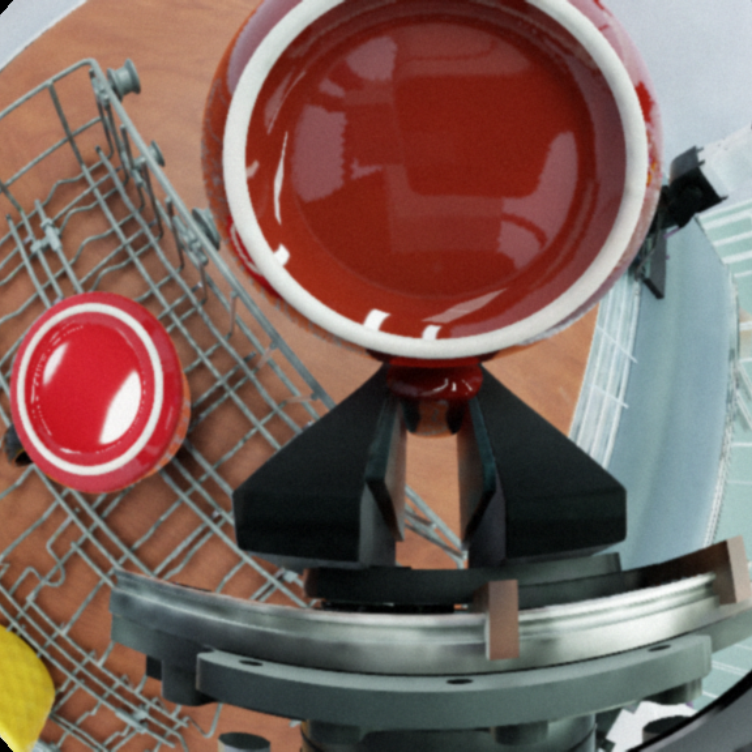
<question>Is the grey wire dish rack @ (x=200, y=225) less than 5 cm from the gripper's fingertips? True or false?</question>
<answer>False</answer>
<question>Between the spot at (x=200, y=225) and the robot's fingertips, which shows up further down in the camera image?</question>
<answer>The robot's fingertips</answer>
